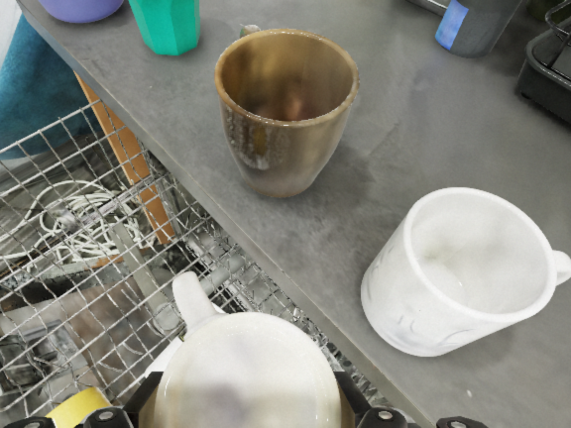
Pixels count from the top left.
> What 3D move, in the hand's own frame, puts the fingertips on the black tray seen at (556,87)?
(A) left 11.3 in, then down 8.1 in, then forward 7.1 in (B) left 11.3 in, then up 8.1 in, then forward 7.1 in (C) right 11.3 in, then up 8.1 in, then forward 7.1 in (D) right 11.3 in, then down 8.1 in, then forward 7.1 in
(C)
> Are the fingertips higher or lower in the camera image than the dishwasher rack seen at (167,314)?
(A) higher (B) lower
(B)
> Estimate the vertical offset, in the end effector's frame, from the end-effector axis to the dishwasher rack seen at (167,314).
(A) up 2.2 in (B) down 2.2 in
(B)
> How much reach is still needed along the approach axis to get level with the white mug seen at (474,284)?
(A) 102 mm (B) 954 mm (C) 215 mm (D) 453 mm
(A)
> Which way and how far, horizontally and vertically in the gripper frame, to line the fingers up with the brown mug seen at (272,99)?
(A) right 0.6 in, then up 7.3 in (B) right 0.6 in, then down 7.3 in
(A)
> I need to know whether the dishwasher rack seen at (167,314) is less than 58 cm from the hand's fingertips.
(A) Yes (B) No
(A)
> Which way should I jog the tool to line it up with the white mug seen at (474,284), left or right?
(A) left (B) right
(B)
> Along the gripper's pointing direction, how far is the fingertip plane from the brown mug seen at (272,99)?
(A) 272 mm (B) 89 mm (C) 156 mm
(C)
